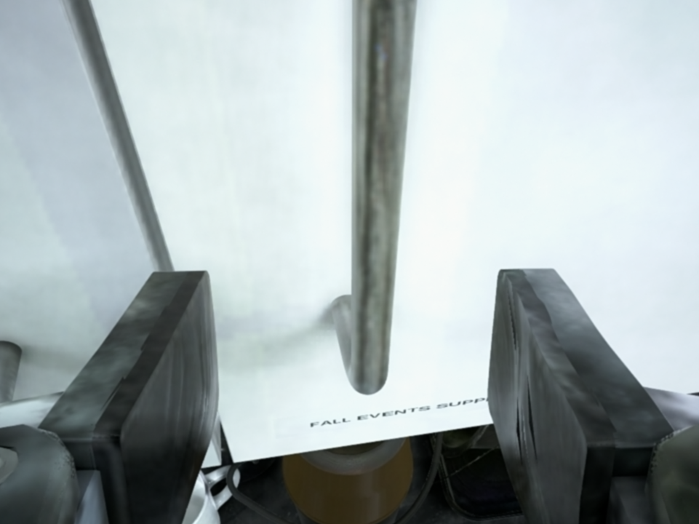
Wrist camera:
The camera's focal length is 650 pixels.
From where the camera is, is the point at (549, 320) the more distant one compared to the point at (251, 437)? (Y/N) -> N.
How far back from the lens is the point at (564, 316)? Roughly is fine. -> Roughly 3 inches.
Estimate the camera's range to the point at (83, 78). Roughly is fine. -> Roughly 4 inches.
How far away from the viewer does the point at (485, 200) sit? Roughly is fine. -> Roughly 6 inches.
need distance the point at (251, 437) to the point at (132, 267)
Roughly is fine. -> Roughly 3 inches.
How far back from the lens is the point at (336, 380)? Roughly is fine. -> Roughly 7 inches.
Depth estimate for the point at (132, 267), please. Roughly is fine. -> Roughly 5 inches.
